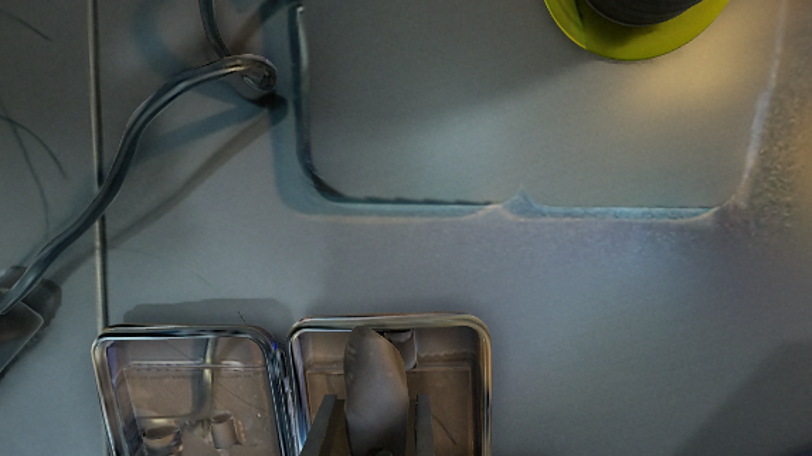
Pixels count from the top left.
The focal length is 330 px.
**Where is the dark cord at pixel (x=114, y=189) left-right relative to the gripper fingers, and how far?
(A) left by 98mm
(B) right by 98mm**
A

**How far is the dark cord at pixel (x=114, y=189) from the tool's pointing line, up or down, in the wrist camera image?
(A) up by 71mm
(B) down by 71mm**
A

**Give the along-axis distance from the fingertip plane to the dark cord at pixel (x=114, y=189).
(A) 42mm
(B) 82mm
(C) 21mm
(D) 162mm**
A

